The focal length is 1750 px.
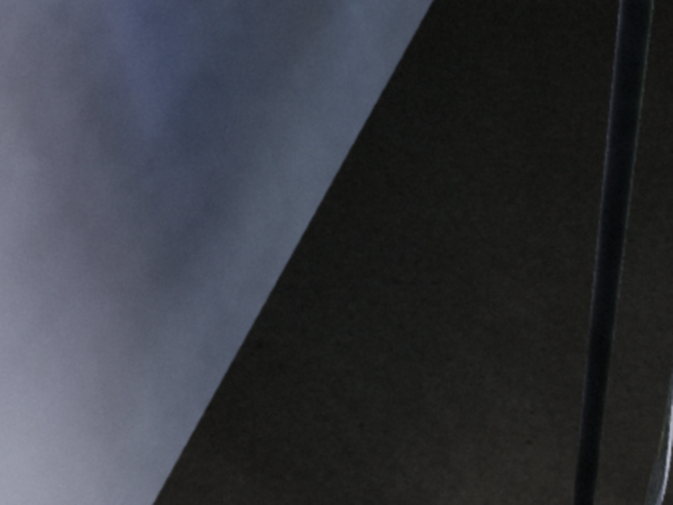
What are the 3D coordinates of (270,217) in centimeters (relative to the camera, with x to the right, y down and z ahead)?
(-10.0, -5.3, 270.1)

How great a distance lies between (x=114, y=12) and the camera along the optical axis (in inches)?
80.37

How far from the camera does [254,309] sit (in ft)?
9.044

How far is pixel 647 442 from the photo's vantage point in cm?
260.3

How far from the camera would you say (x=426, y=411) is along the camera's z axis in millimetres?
2660

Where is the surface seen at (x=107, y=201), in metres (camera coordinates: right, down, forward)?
(-0.280, -0.063, 2.174)

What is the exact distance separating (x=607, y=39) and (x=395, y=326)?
0.684 meters

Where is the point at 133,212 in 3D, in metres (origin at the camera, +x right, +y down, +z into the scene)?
(-0.257, -0.051, 2.250)

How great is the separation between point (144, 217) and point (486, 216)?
29.47 inches

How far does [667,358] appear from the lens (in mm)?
2680

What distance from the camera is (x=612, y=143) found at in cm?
139.4

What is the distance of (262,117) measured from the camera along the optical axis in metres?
2.550

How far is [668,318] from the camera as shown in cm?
272.0

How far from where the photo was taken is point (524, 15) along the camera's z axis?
308.3 cm
